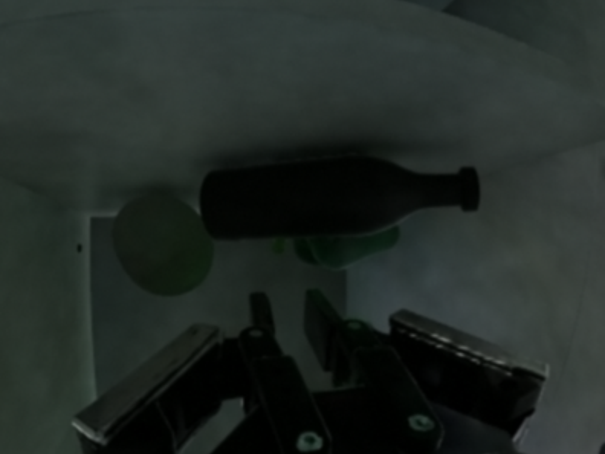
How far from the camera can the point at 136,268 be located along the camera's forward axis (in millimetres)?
188

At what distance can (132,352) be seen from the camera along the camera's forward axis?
0.292 meters

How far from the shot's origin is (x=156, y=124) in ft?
0.341

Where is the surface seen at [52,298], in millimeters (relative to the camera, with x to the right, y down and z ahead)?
(-155, 44, 197)

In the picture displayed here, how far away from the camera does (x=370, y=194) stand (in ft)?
0.424

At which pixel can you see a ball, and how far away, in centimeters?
(182, 245), 19.0 centimeters

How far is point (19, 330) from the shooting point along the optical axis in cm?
14.6

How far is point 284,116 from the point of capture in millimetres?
107

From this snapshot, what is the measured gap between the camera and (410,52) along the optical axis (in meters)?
0.072

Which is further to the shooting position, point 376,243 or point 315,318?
point 376,243

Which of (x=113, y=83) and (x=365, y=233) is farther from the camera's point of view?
(x=365, y=233)

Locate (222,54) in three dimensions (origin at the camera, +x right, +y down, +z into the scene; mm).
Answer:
(-15, -35, 70)

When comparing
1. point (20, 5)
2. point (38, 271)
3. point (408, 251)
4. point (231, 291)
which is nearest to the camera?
point (20, 5)

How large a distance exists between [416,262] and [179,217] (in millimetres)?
154

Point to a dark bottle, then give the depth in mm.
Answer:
[312, 207], 135 mm

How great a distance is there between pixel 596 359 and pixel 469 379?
0.064 metres

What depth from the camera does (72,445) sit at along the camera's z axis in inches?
7.82

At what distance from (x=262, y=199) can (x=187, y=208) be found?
0.268 feet

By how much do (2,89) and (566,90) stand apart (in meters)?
0.140
